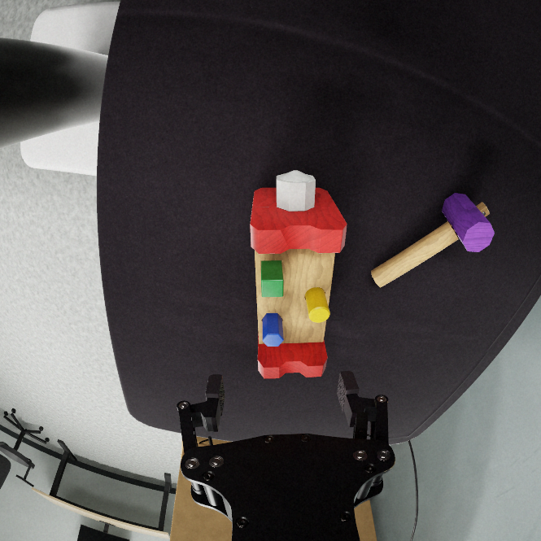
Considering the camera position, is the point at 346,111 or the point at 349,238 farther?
the point at 349,238

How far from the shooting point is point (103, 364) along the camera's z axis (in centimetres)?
152.6

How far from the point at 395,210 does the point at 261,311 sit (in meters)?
0.151

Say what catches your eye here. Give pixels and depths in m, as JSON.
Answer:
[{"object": "red notched block", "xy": [328, 237], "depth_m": 0.174}, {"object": "handle", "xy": [423, 246], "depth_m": 0.244}, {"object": "round peg", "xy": [314, 307], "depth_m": 0.209}, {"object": "square peg", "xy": [272, 269], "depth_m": 0.204}, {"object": "bar", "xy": [290, 189], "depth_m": 0.187}, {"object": "hex peg", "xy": [275, 334], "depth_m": 0.221}]

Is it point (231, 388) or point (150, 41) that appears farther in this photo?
point (231, 388)

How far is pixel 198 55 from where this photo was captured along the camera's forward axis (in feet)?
0.591

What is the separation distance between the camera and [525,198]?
240 mm

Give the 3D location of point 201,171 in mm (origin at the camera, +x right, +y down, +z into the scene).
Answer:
(-58, -82, 233)

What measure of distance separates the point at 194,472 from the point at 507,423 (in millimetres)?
845

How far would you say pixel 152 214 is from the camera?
25.2cm

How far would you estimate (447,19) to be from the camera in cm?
15.3

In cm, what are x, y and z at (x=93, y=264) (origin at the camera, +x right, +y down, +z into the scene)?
(-77.5, -1.7, 114.6)

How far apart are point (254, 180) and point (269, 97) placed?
0.070 meters

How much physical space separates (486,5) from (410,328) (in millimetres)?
368

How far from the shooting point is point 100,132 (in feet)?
0.683

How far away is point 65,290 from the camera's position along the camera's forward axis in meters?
1.224

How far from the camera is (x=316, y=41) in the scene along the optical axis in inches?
6.90

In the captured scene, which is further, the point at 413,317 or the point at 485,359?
the point at 485,359
